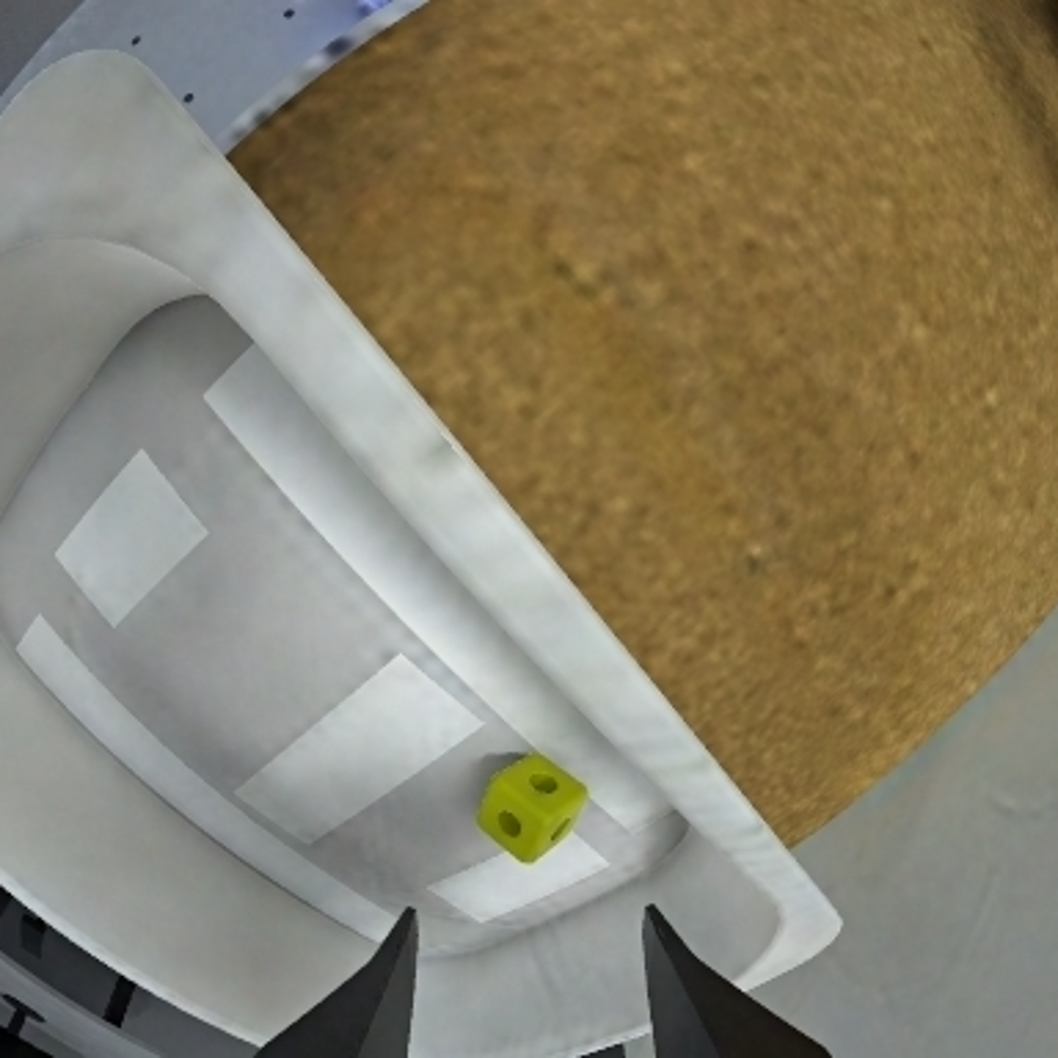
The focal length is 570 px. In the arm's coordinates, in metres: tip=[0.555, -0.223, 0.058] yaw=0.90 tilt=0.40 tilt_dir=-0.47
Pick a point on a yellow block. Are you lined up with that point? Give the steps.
Yellow block: at (519, 792)
Going straight down, the gripper lands at: (506, 716)
Error right in the picture ≈ 0.003 m
Error up in the picture ≈ -0.017 m
Picture right, in the arm's axes = (cos(yaw), sin(yaw)) = (cos(0.90), sin(0.90)) = (0.622, 0.783)
Picture up, in the arm's axes = (-sin(yaw), cos(yaw)) = (-0.783, 0.622)
Move = error right * picture right + error up * picture up = 0.003 * (0.622, 0.783) + (-0.017) * (-0.783, 0.622) = (0.015, -0.008) m
Target = tip + move = (0.555, -0.223) + (0.015, -0.008) = (0.570, -0.231) m
Length of the move = sqrt(0.015^2 + (-0.008)^2) = 0.017 m
Lined up (within 0.02 m)? 0.017 < 0.02, so yes
